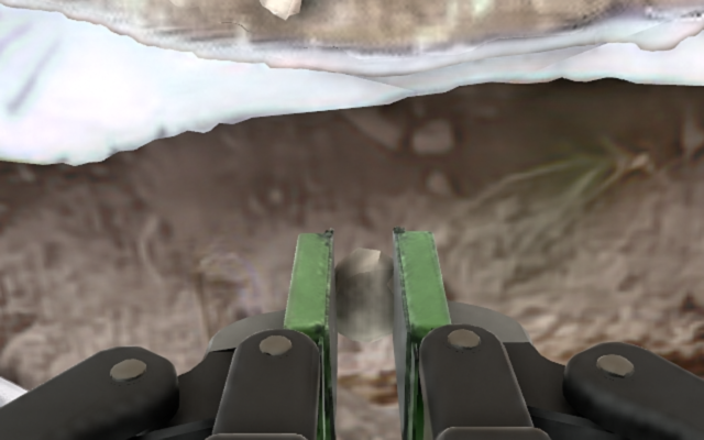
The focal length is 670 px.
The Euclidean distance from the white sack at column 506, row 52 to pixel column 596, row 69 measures 3.5 centimeters.
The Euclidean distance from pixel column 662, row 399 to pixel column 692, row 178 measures 22.8 centimeters.
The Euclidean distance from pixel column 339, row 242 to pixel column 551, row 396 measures 20.1 centimeters.
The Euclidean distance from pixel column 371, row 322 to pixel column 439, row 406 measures 5.3 centimeters.
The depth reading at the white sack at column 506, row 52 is 24.5 centimeters.
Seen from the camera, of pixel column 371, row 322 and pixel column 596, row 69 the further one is pixel column 596, row 69.
